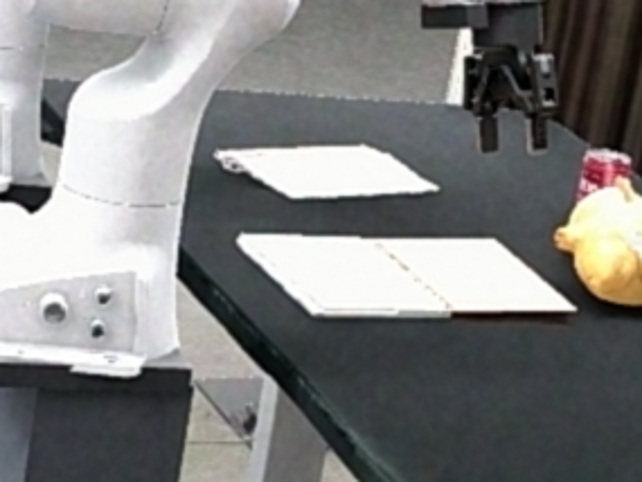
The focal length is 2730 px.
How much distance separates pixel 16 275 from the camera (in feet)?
7.65

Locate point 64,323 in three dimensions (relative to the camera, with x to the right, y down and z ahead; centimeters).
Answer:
(-21.9, 7.0, 234.6)

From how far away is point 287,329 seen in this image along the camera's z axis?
257.1 centimetres

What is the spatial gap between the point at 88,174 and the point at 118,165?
2.8 centimetres

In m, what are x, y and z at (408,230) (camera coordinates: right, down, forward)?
(0.095, -0.011, 2.945)

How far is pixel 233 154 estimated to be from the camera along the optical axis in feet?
10.02

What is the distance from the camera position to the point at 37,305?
7.664ft

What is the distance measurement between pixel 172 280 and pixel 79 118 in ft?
0.56

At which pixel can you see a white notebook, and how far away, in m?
[388, 188], 3.077 m

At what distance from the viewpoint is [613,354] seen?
265.9cm

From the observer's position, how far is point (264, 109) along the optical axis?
10.943 feet

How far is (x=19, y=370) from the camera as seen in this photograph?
2.32 meters

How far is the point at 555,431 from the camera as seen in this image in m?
2.43
